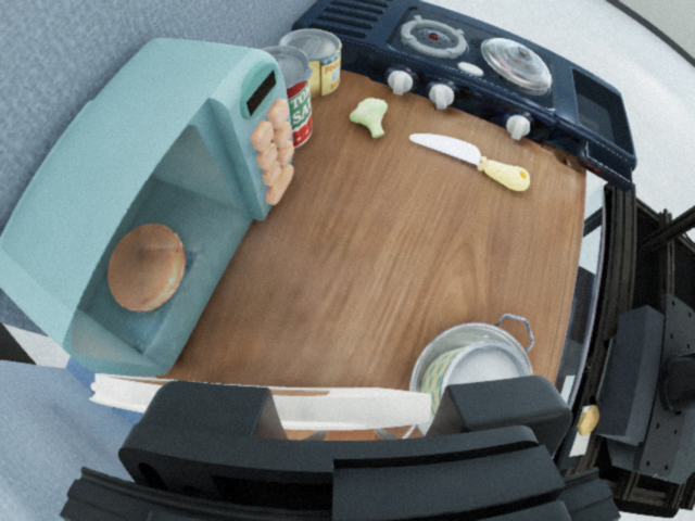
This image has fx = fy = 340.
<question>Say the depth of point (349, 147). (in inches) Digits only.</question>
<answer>12.8</answer>
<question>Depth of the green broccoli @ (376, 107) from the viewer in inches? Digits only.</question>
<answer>12.1</answer>
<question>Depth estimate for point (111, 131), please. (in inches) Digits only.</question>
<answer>6.0</answer>
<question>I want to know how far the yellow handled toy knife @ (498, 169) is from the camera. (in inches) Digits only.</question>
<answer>12.1</answer>
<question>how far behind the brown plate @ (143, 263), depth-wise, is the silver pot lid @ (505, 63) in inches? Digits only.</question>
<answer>2.6</answer>
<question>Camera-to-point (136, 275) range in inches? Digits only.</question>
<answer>9.3</answer>
